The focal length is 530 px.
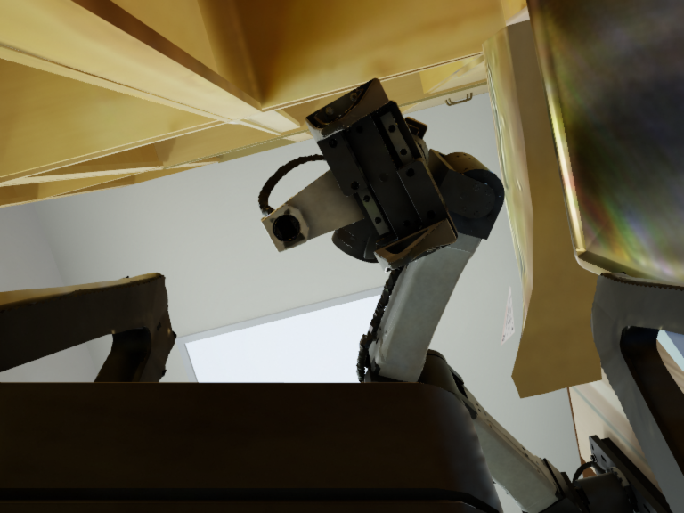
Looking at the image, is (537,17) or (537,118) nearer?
(537,17)

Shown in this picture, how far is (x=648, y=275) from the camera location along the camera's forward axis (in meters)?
0.340

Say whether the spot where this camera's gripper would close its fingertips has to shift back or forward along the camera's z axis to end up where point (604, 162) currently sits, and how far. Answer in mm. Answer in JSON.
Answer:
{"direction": "forward", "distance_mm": 248}

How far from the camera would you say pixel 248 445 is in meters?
0.028

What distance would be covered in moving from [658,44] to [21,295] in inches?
12.37

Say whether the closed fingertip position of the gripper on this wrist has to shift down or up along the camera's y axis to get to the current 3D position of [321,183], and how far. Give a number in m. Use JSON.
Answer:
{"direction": "up", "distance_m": 0.070}

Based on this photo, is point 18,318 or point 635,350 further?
point 635,350

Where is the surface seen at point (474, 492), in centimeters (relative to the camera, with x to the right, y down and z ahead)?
(0.7, 1.2, 2.6)

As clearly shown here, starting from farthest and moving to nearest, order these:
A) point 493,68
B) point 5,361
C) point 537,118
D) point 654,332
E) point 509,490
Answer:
point 509,490 → point 493,68 → point 537,118 → point 654,332 → point 5,361

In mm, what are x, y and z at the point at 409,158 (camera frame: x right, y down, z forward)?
(52, -76, 409)

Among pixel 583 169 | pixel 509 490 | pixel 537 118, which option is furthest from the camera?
pixel 509 490

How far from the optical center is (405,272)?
543 mm

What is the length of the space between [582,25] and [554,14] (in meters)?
0.039

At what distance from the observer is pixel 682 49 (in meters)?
0.258

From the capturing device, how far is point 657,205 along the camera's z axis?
1.026ft

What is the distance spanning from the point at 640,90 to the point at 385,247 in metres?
0.196

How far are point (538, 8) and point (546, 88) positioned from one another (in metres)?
0.058

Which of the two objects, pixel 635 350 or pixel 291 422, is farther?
pixel 635 350

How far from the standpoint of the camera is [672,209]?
299mm

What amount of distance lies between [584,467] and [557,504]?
148 mm

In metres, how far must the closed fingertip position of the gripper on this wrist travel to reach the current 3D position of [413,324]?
0.448

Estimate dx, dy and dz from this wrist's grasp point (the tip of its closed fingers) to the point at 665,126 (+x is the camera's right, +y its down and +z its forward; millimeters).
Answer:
(169, -81, 174)

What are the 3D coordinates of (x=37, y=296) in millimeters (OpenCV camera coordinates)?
(-40, 5, 69)

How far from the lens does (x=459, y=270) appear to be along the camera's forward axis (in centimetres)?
52.7

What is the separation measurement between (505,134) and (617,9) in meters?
0.302

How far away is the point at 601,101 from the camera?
344mm

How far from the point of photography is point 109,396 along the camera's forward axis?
0.032 meters
